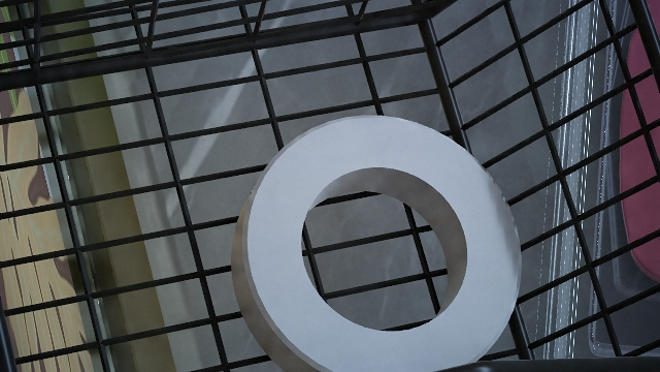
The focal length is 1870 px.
[request] At what distance from the camera does the spot at pixel column 201, row 21 appear? Round it.
[reply] 29 in
[request] What distance is the spot at pixel column 517, row 182 from the camera at? Round it.
[reply] 28 in
[request] How far off is the black wire basket at column 228, row 45 from whoever took this picture? Round it.
[reply] 17 in
[request] I'd like the distance from the camera to the spot at pixel column 502, row 287. Round it.
[reply] 16 in
[request] I want to know how far the spot at pixel column 443, row 149 is from the camera. Round it.
[reply] 17 in
[request] Say which is more distant from the camera: the spot at pixel column 221, row 27 or the spot at pixel column 508, row 365.
[reply] the spot at pixel column 221, row 27
[request] From where this photo was taken, how far away is the spot at pixel column 260, row 352? Round it.
[reply] 28 in
